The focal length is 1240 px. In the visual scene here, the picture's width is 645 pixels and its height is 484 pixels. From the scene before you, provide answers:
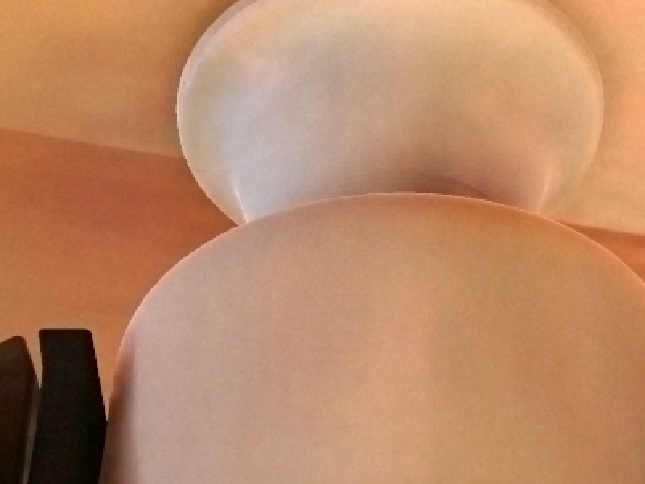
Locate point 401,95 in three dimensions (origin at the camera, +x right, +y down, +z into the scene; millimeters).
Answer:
(7, -13, 107)

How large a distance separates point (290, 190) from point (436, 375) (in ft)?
0.114

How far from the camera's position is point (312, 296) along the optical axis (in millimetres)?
83

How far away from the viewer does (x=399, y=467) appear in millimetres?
74

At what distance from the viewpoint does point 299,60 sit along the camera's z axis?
11.1cm

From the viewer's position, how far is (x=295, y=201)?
0.108 metres

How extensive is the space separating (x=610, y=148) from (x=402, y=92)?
35 millimetres

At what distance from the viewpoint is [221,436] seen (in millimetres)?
79

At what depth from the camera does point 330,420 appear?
0.077m

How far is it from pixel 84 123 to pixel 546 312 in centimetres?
6.4

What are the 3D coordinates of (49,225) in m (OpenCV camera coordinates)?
(-0.031, -0.002, 0.143)

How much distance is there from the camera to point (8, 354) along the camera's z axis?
93 millimetres

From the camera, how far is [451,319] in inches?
3.18

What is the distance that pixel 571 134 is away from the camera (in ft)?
0.393

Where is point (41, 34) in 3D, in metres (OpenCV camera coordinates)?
(-0.027, -0.020, 0.122)

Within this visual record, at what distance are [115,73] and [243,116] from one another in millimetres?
18

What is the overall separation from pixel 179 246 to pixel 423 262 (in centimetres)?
6.6
